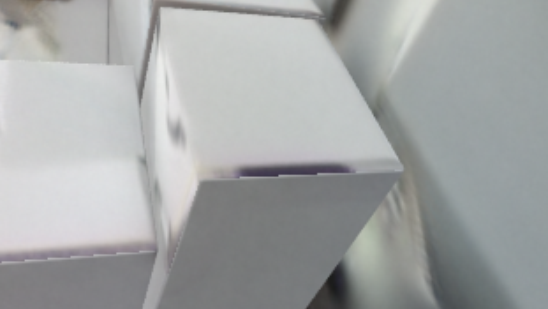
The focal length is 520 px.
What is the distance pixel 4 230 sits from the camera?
0.14m

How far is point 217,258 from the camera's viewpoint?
155 millimetres

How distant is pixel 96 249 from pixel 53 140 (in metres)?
0.04

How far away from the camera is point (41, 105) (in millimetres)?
173

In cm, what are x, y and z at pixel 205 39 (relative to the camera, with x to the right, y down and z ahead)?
(-2.2, -3.6, 16.9)

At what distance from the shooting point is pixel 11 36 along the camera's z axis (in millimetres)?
194

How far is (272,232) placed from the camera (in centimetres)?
15.4

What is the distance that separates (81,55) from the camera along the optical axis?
19.8 cm

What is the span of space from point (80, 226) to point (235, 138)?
0.05 m

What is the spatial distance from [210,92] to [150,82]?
42 millimetres

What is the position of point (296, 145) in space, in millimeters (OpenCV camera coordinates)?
(6, -2, 146)

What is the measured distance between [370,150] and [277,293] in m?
0.07

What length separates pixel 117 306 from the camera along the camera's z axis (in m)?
0.16

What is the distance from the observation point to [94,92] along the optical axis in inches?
7.28

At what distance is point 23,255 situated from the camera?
13.5cm

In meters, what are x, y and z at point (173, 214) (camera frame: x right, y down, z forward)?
(-0.029, 0.017, 0.148)

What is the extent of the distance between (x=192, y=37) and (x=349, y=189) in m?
0.07

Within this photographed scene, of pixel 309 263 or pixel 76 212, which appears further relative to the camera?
pixel 309 263
